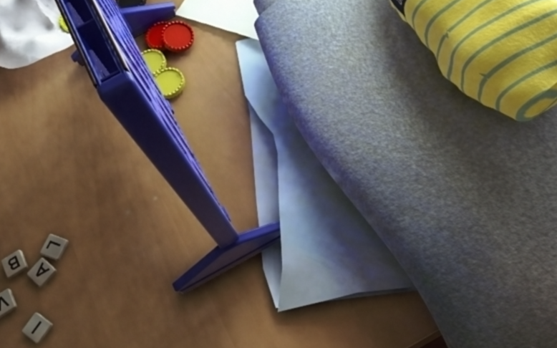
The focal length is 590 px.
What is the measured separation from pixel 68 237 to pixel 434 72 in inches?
12.84

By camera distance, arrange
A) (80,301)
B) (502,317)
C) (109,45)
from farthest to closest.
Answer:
(80,301) → (502,317) → (109,45)

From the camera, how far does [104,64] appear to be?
11.65 inches

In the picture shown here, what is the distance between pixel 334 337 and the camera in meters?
0.43

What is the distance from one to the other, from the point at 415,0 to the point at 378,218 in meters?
0.14

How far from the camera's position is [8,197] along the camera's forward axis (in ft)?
1.73

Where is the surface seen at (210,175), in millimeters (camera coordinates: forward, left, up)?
(503, 59, -1)

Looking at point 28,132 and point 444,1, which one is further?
point 28,132

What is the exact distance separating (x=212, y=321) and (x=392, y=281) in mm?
140

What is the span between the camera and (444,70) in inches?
14.74

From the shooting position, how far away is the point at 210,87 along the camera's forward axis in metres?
0.54

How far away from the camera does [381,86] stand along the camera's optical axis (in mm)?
412

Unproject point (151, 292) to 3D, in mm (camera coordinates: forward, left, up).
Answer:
(466, 102, -95)

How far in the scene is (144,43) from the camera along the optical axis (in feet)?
1.90

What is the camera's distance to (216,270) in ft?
1.49

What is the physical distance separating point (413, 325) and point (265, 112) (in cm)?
21.1

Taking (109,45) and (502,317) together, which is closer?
(109,45)
